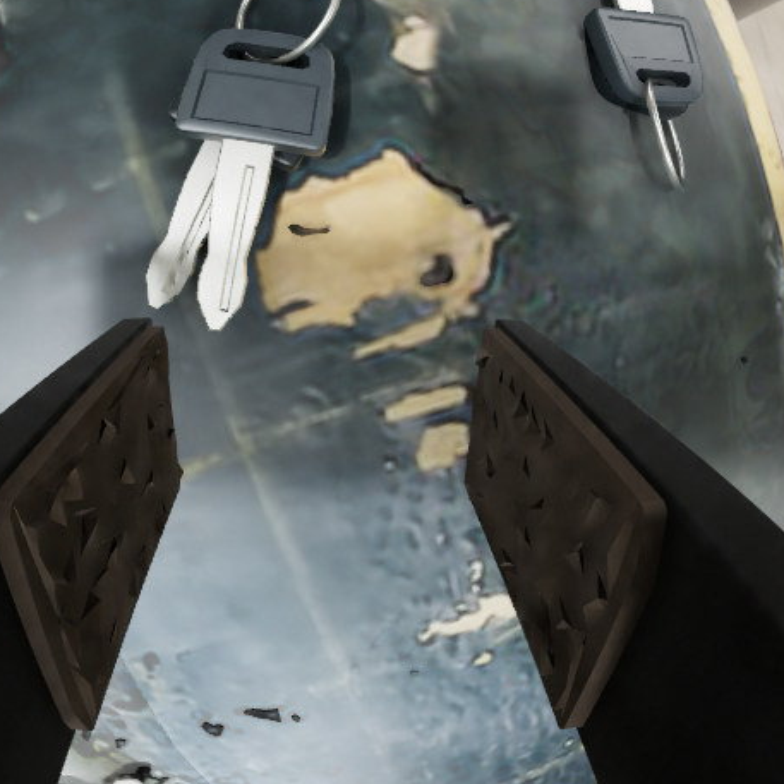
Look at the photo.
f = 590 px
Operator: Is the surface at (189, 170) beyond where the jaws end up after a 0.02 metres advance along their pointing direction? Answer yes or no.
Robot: yes
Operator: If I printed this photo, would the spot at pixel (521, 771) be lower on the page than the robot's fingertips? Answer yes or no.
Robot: Yes.
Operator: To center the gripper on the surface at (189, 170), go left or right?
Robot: I'd say left.
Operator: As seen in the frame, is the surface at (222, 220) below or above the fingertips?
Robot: The surface at (222, 220) appears above the fingertips in the frame.
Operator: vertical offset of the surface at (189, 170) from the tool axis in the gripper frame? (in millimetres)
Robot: Move the gripper 33 millimetres up.
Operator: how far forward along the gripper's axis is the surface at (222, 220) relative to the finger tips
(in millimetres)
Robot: Something like 26 millimetres.
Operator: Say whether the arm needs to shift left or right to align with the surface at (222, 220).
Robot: Left.
